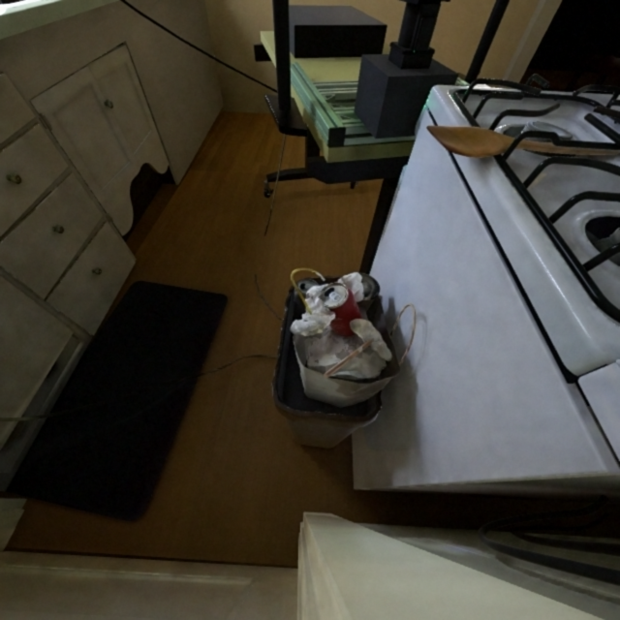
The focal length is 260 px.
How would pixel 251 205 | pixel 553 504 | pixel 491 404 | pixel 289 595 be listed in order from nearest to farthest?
1. pixel 491 404
2. pixel 289 595
3. pixel 553 504
4. pixel 251 205

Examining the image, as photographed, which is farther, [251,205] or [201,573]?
[251,205]

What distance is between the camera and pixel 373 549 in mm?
200

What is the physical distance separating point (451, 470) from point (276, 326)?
99.2cm

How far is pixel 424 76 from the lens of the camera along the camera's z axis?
47.9cm

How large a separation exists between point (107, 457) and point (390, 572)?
1129 millimetres

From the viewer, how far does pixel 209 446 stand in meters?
0.942

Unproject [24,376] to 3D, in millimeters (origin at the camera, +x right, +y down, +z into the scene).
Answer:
(-942, 219, 874)

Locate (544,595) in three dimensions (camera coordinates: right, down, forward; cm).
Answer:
(17.3, 21.0, 19.5)

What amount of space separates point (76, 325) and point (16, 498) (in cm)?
58.3

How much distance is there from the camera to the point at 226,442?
0.950 meters

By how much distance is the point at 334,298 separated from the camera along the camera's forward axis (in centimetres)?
45.6

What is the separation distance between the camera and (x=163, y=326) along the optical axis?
1.216 meters

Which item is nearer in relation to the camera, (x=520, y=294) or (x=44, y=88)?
(x=520, y=294)

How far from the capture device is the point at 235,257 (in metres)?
1.510

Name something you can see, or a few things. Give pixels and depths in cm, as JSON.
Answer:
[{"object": "drawer", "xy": [46, 232], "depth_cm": 92.7}, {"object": "black stove grate", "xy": [605, 254], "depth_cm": 19.2}, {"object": "cabinet door", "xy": [86, 113], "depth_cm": 108.5}]

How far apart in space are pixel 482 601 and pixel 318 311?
35.6 cm

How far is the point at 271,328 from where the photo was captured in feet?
4.054
